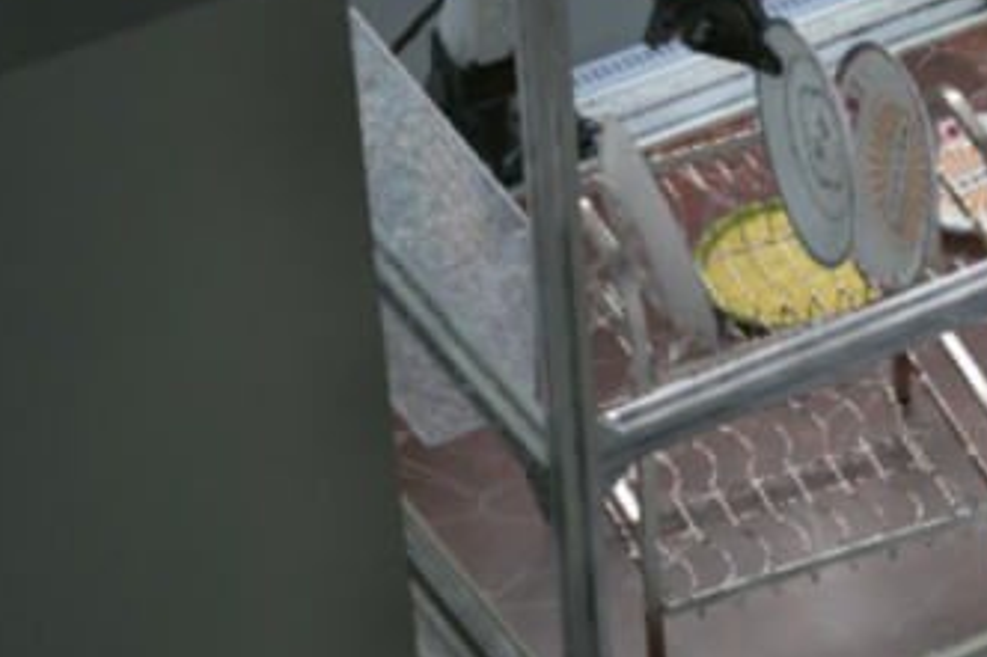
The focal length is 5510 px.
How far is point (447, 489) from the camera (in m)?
4.597
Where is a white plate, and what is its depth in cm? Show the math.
Position in the image: (801, 144)
Endpoints: (778, 15), (841, 267)
Apparent span = sqrt((841 - 778)**2 + (267 - 15)**2) = 260 px
Actual span ~ 20.1 cm
Distance = focal length * actual span / apparent span = 5510 * 20.1 / 260 = 426.0 cm
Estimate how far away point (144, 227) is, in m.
3.684
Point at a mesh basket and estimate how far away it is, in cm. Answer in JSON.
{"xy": [492, 182], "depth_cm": 432.4}
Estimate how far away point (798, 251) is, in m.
4.815
